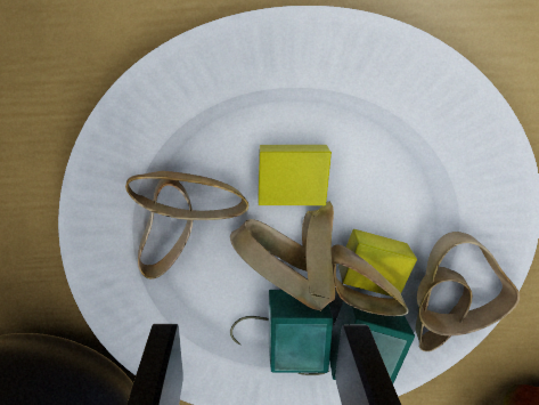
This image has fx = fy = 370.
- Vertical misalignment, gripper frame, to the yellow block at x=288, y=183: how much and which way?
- 1.6 centimeters up
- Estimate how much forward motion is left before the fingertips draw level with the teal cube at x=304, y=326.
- 6.7 centimeters
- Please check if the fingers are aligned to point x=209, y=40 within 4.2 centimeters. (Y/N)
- N
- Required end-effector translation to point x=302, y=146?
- 2.2 centimeters to the right; 3.1 centimeters up; 8.7 centimeters forward
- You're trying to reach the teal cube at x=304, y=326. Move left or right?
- Right
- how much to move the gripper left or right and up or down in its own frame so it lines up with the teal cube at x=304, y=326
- 2.5 centimeters to the right; 5.8 centimeters down
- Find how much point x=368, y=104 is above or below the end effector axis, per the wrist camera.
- 5.1 centimeters up
